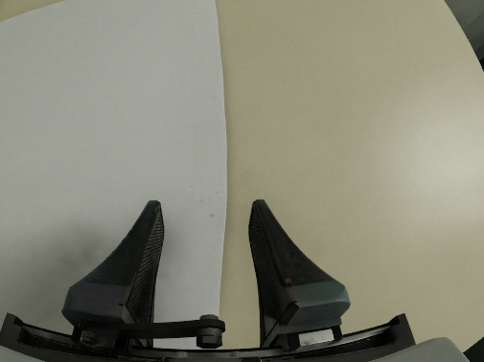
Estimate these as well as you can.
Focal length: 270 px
L/R of the spot at pixel x=344, y=145 w.r.t. gripper	right
required lateral move for the spot at pixel x=313, y=9	right
jaw tips to the spot at pixel x=344, y=145 forward along the gripper's pointing direction	75 millimetres
the spot at pixel x=313, y=9 forward separation from fingertips along the gripper's axis	188 millimetres
